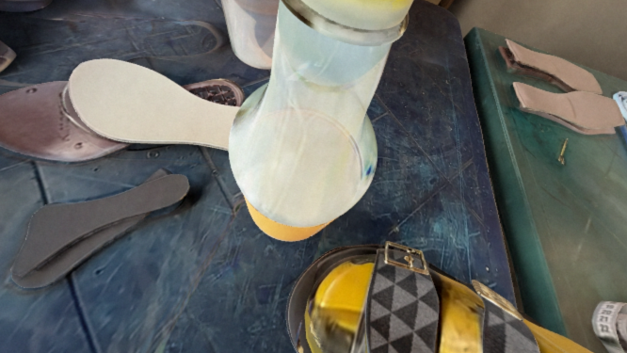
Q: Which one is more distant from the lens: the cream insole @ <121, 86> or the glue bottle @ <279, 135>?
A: The cream insole.
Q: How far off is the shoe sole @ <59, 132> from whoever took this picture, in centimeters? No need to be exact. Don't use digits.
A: Twenty-two centimetres.
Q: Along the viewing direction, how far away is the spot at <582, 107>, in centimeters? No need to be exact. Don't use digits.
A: Forty-one centimetres.
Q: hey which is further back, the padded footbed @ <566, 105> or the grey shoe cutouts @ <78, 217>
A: The padded footbed.
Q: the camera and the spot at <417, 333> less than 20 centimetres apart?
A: Yes.
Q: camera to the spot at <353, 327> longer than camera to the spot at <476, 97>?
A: No.
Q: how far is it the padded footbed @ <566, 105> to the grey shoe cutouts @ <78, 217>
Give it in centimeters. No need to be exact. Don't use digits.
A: Seventy-five centimetres.
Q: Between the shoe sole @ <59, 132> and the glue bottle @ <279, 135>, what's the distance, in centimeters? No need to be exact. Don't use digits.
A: Twenty-seven centimetres.
